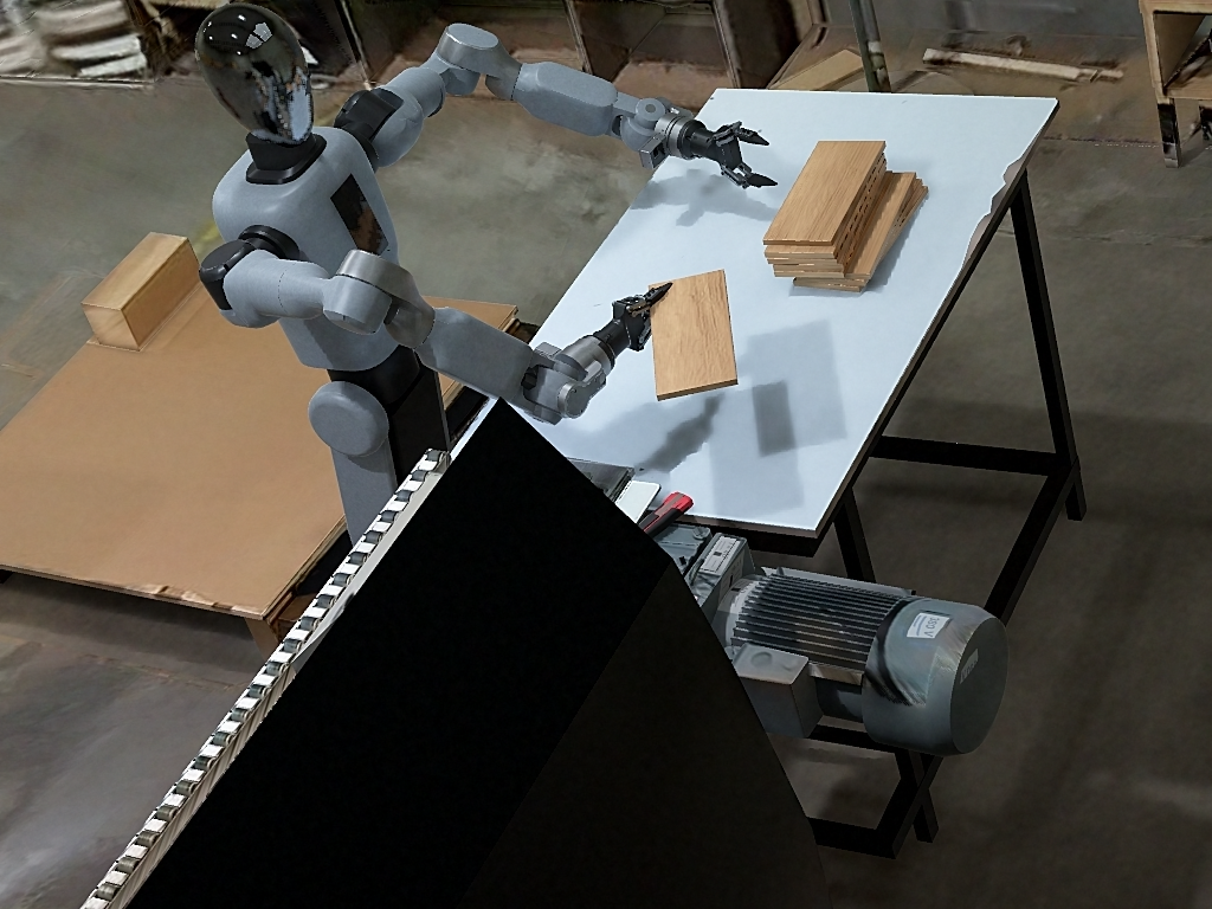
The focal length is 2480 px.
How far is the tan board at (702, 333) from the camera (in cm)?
393.7
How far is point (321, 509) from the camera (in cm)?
530.5
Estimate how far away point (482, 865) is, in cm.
272.4
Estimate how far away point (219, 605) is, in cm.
513.8
